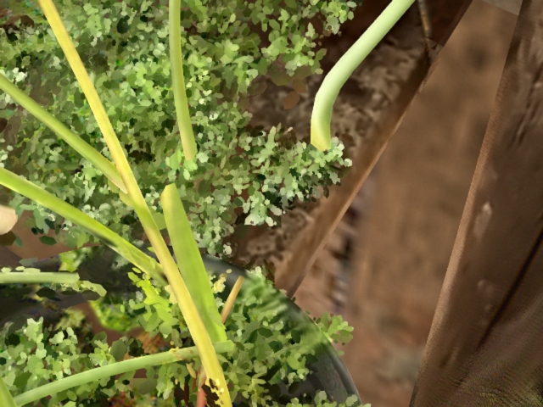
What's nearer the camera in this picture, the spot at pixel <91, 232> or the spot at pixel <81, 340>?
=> The spot at pixel <91, 232>
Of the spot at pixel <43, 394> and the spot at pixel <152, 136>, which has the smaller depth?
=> The spot at pixel <43, 394>
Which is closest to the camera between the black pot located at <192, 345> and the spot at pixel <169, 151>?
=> The black pot located at <192, 345>
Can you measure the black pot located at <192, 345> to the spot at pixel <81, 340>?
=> Approximately 47 mm
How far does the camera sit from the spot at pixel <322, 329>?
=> Approximately 494 mm
